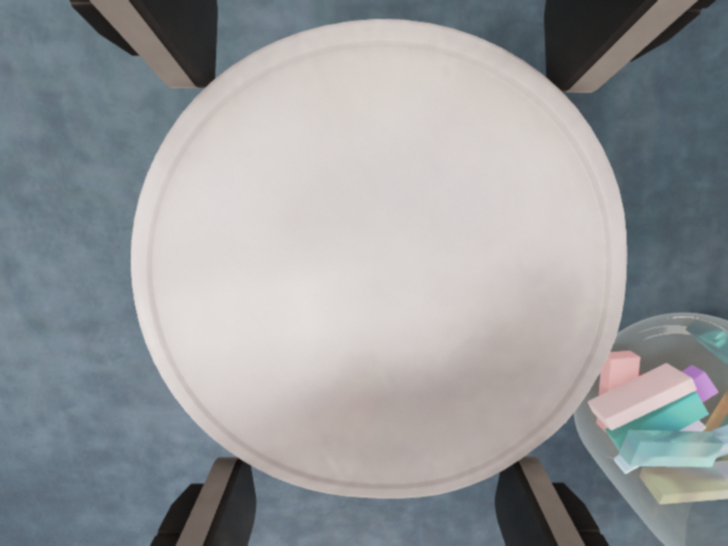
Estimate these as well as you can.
Camera distance of the point at 160,250?
A) 1.6 inches B) 2.8 inches C) 0.9 inches D) 5.0 inches
B
5.1 inches — is the point at 437,413 closer than that to the camera?
A) Yes B) No
A
For the point at 87,252 and the point at 639,543, whose distance to the camera is larger?
A) the point at 639,543 B) the point at 87,252
A
What's the distance from my viewpoint to the point at 145,409?
A) 3.5 inches B) 16.3 inches C) 7.6 inches
C
From the camera, how far is the point at 55,195?
A) 6.5 inches B) 16.1 inches C) 10.2 inches D) 4.1 inches
A
please estimate depth for the point at 684,243
A) 6.8 inches B) 3.7 inches C) 12.5 inches D) 2.0 inches
A
Between the point at 55,195 and the point at 437,413, how far is it?
A) 15.1 inches B) 3.8 inches C) 7.6 inches D) 1.9 inches
C
